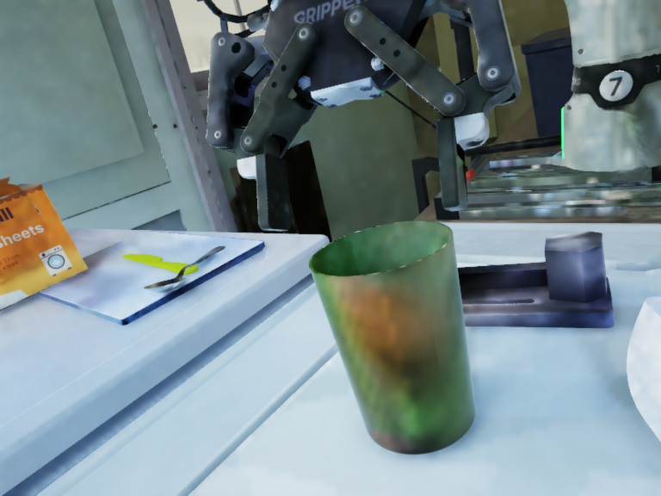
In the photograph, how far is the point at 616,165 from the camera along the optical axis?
68.9cm

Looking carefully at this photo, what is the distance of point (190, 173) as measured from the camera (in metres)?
1.548

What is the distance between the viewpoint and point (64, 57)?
1.248 meters

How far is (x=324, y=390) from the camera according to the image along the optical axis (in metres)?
0.323

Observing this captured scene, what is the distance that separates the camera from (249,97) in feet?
0.919

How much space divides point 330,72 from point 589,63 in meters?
0.577

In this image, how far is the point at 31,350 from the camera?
49.3 centimetres

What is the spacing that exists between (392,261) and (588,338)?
13.1 cm

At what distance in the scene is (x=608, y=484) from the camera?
0.208 metres

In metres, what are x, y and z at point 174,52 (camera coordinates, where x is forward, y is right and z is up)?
(1.456, -0.442, 0.552)

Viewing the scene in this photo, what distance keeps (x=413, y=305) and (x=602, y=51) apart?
607mm

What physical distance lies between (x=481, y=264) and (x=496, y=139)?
0.902 m

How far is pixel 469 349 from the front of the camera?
32.5cm

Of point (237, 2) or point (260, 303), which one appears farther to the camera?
point (237, 2)

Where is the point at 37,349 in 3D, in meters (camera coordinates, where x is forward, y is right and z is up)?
(0.493, -0.281, -0.097)

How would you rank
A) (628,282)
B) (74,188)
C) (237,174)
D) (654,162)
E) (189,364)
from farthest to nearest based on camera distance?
(237,174) > (74,188) > (654,162) > (189,364) > (628,282)

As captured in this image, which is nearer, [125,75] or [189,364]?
[189,364]
